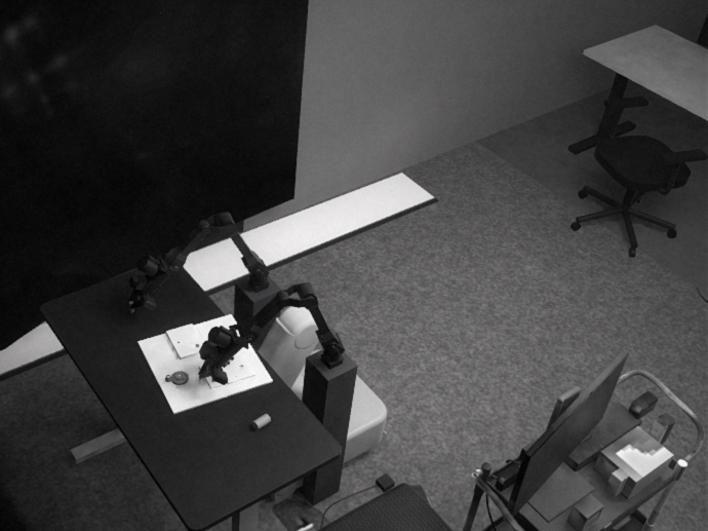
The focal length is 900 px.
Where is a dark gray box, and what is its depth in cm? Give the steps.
Location: (581, 518)
Opposite edges: (572, 525), (598, 500)
Apparent size = √((598 − 572)² + (525 − 500)²) = 36 px
Real size ≈ 11.6 cm
Distance = focal length × real size / apparent size = 900 × 11.6 / 36 = 290.0 cm
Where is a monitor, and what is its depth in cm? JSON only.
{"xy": [544, 462], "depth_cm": 276.2}
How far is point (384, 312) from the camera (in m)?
4.79
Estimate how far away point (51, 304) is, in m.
3.53
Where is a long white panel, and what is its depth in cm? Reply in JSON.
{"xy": [297, 235], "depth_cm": 523.4}
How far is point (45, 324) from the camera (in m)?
4.54
